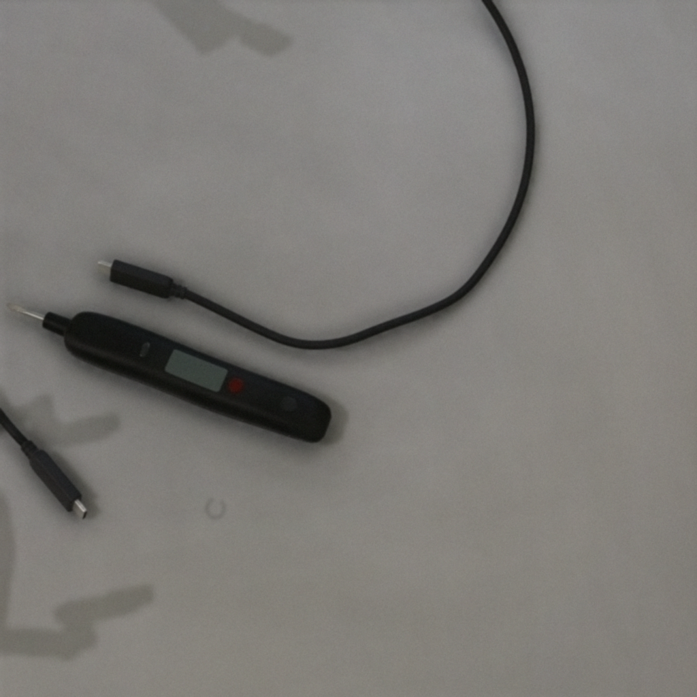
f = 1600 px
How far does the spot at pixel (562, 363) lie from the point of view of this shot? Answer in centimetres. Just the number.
77.8

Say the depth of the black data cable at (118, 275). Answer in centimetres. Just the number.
75.7

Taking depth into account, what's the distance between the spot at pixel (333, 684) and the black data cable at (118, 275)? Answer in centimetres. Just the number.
21.5

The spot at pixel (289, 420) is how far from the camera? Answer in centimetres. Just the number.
72.9

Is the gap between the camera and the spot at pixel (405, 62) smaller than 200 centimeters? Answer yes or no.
yes

